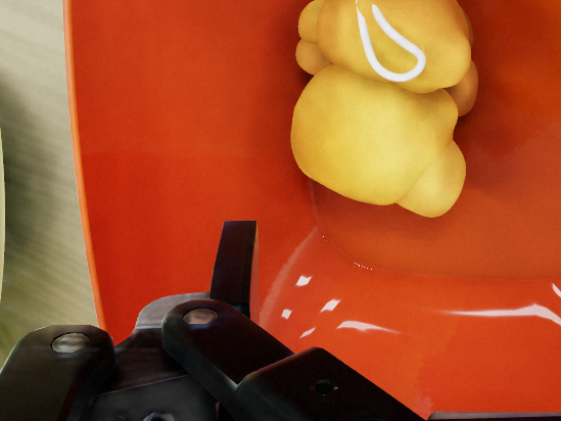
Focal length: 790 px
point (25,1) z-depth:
293 millimetres
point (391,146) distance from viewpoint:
224 millimetres
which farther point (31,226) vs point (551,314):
point (31,226)
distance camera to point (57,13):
291 millimetres
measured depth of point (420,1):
215 millimetres
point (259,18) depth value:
251 millimetres
